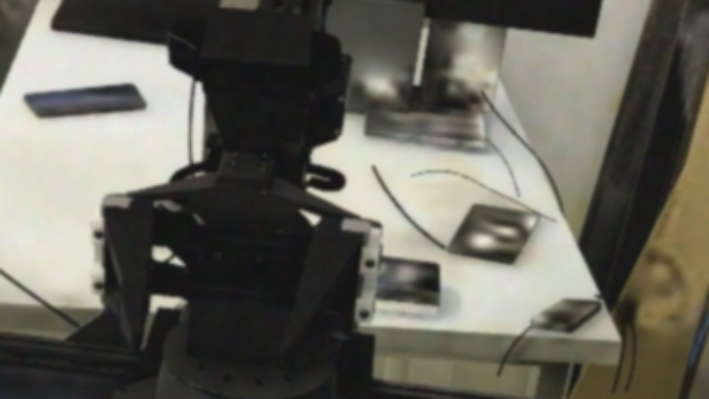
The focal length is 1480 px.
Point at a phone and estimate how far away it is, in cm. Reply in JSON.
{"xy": [117, 93], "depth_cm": 178.6}
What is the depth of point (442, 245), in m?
1.51
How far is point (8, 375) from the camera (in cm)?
118.9
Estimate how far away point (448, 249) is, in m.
1.50
